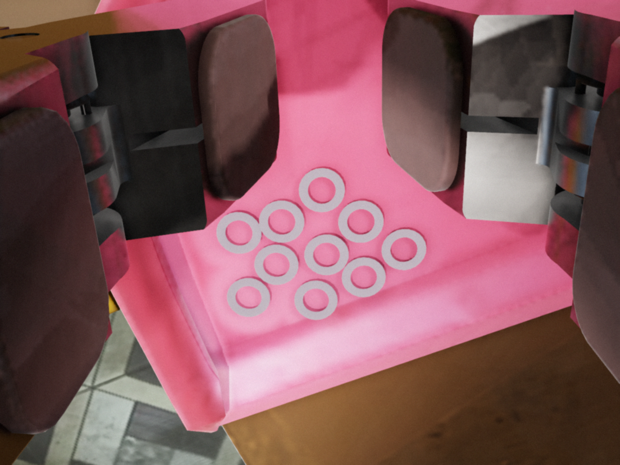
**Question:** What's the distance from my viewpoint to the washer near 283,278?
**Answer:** 197 mm

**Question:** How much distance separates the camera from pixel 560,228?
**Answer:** 96 mm

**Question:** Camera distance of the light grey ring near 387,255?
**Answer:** 194 mm

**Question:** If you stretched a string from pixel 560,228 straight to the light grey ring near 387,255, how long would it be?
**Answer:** 98 mm

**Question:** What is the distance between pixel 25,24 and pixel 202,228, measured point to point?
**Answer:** 100 mm

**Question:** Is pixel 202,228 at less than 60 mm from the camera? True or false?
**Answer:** false

